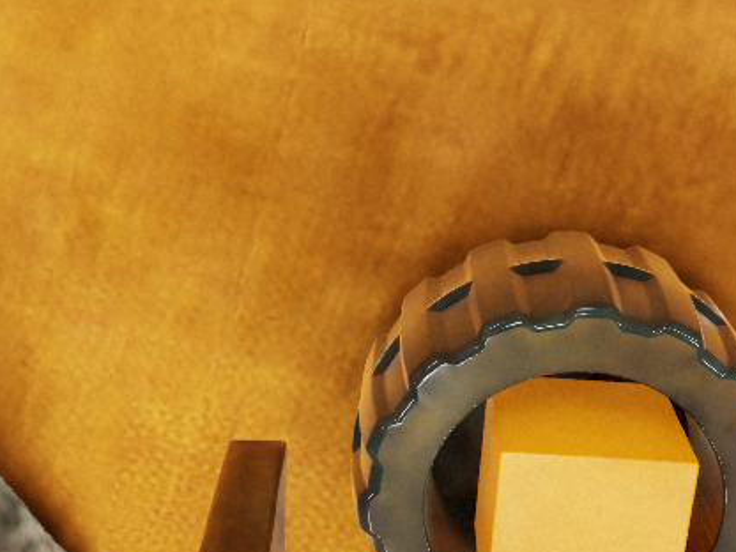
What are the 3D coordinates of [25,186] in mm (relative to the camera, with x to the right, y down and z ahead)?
(-51, -13, 186)

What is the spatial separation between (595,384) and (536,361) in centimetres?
2.2

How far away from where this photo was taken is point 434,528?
17.4 centimetres

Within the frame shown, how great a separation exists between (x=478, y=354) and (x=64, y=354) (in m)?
0.072

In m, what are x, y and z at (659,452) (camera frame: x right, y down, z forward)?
(0.037, 0.022, 0.157)

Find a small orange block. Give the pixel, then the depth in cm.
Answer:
(567, 450), 15.6 cm

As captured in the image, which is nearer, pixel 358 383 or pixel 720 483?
pixel 720 483

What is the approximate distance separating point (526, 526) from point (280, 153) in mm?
65

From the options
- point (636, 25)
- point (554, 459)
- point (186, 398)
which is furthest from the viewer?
point (186, 398)

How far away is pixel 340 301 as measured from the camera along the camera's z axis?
0.623 feet

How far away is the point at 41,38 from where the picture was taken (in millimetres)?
178

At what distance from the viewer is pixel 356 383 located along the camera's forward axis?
194 millimetres

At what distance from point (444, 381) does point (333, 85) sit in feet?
0.157

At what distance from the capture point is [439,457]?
7.21 inches

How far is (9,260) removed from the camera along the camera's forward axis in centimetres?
18.9

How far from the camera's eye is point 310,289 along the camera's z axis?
0.189 metres

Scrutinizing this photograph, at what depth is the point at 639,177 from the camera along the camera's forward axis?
0.183 m

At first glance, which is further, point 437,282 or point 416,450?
point 437,282
